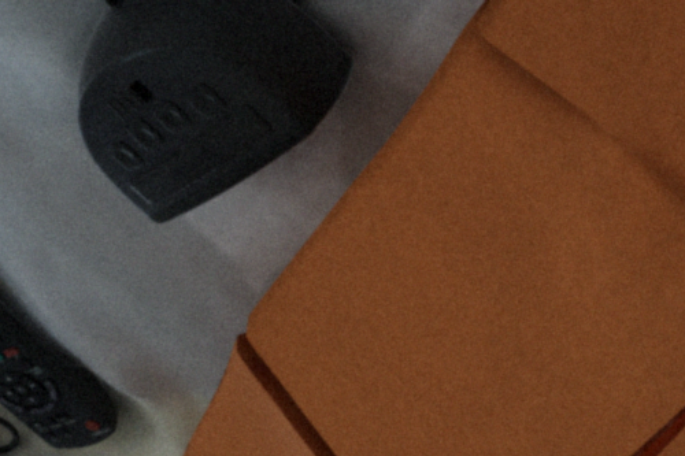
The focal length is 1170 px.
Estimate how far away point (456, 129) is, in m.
0.343
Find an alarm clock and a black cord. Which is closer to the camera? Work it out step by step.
Alarm clock: pixel (176, 137), depth ≈ 40.0 cm
Black cord: pixel (14, 445), depth ≈ 69.8 cm
Compare the depths: 40.0 < 69.8
Closer to the camera: alarm clock
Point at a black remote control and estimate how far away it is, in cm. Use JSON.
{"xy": [29, 381], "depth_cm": 60.8}
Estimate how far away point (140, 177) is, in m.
0.419
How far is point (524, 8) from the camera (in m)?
0.310
